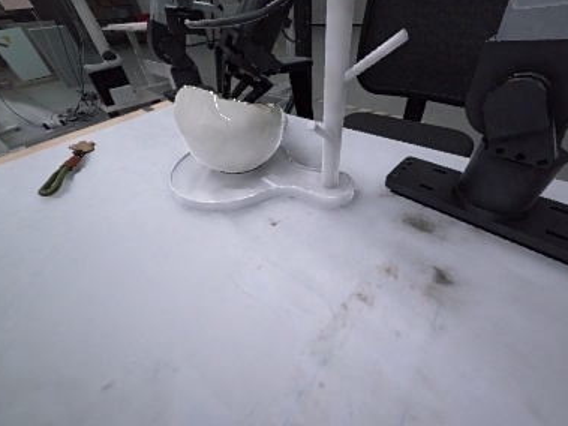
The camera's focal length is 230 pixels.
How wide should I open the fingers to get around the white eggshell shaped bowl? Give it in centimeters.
8.5 centimeters
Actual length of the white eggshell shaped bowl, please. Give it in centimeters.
12.5 centimeters
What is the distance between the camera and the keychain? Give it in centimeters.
39.3 centimeters
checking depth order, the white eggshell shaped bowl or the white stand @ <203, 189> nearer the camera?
The white eggshell shaped bowl
